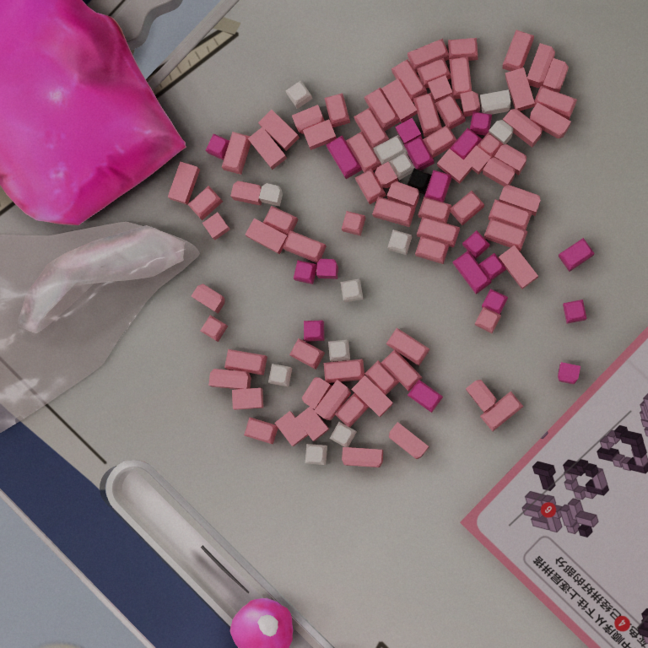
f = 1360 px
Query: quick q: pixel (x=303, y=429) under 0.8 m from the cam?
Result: Yes
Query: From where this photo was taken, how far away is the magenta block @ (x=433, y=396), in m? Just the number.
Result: 0.564
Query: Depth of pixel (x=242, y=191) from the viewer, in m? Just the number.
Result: 0.584
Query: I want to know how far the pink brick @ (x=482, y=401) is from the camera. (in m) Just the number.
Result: 0.560
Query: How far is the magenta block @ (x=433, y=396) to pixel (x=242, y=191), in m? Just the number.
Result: 0.121
